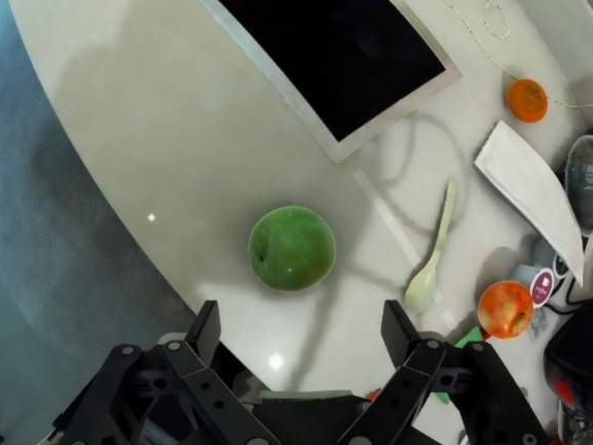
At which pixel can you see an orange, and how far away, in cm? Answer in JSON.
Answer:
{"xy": [531, 107], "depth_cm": 23.6}

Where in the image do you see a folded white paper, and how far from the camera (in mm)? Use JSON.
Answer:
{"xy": [538, 199], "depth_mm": 257}

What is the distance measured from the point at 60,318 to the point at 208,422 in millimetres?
1671

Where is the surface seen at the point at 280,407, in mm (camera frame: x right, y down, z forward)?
(-5, 56, 78)

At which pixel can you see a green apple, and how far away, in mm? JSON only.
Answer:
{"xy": [285, 257], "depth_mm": 211}

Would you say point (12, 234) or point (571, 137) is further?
point (12, 234)

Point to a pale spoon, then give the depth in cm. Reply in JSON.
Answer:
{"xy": [425, 278], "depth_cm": 28.9}

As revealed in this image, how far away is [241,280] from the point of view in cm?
28.2

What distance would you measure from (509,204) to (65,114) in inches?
19.94

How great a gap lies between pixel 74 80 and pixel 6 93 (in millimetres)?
1634

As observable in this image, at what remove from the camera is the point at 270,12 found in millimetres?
509

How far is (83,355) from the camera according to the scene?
3.825 ft

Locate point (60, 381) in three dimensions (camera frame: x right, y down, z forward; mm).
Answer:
(-1416, 937, 1179)

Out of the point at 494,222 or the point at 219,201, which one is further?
the point at 494,222

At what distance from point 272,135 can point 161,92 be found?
122 mm

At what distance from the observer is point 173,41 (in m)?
0.246

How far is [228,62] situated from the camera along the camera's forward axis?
0.254m

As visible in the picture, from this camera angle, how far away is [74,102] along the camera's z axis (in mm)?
246

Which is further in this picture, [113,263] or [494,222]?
[113,263]

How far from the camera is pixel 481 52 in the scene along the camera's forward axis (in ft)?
0.869

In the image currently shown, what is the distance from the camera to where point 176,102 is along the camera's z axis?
10.07 inches
